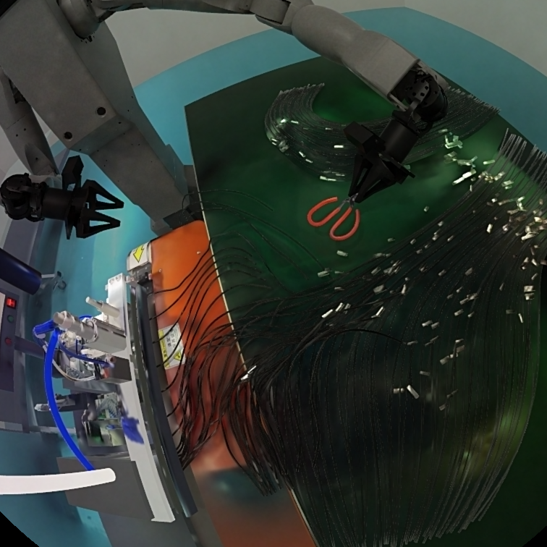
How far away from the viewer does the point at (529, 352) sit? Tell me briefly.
Approximately 0.298 metres.
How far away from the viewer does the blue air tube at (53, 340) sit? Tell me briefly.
Approximately 0.324 metres.
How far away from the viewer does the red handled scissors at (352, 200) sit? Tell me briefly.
Approximately 0.441 metres.
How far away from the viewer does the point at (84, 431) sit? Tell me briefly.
Approximately 0.564 metres.
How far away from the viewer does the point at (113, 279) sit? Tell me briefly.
Approximately 0.469 metres.
